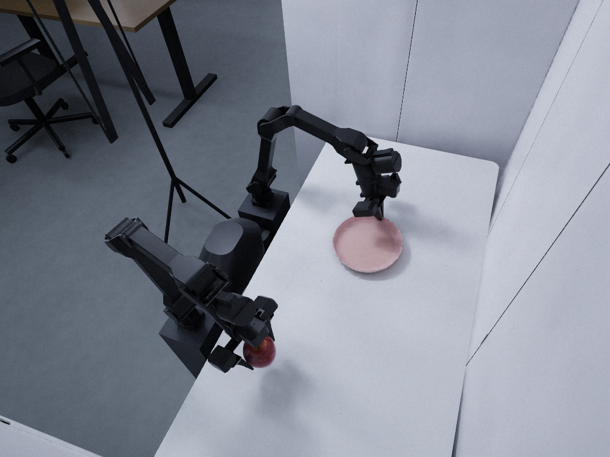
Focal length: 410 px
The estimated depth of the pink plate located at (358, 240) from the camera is 47.6 inches.
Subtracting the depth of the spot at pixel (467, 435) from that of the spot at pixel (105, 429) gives 32.7 inches.
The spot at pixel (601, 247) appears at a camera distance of 17.4 inches.
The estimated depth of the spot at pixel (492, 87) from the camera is 49.5 inches.
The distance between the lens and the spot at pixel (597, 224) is 18.3 inches.
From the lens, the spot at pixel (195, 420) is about 36.8 inches away.
